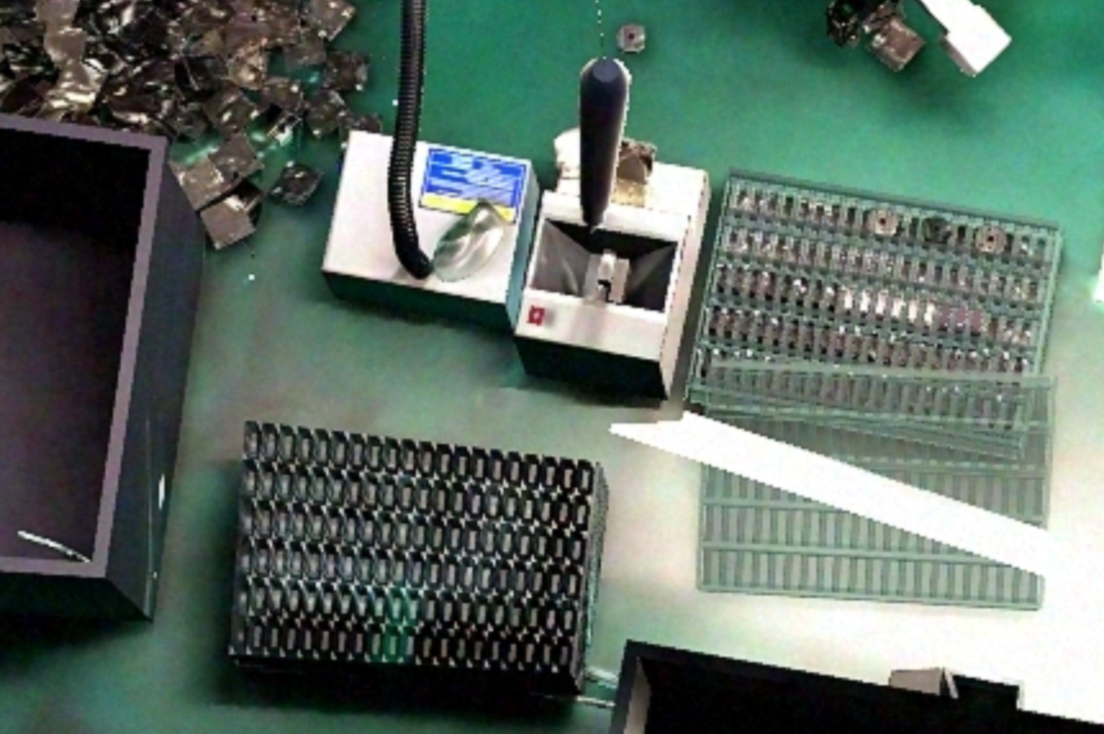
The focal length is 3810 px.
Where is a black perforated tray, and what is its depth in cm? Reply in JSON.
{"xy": [465, 529], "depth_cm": 319.9}
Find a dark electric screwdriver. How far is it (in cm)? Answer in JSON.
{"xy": [596, 173], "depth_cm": 310.1}
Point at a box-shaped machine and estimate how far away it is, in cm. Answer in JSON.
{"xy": [596, 337], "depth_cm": 321.0}
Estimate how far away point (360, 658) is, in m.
3.185
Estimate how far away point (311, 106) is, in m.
3.416
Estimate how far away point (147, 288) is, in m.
3.139
